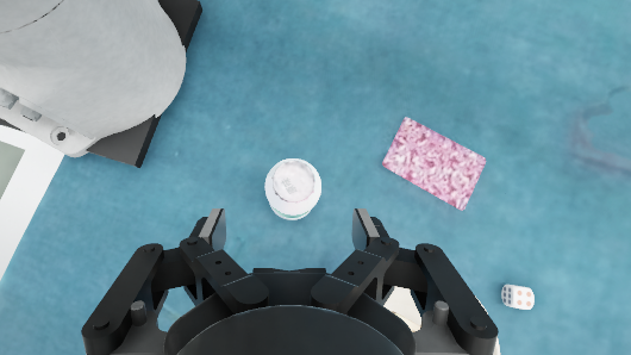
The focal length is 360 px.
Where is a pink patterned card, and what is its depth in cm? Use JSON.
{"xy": [425, 156], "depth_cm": 33.7}
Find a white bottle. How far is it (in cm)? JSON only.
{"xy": [282, 188], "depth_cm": 21.9}
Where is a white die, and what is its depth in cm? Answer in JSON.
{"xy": [511, 298], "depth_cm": 30.1}
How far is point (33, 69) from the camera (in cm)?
23.2
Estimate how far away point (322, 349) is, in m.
0.08
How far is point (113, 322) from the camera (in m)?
0.12
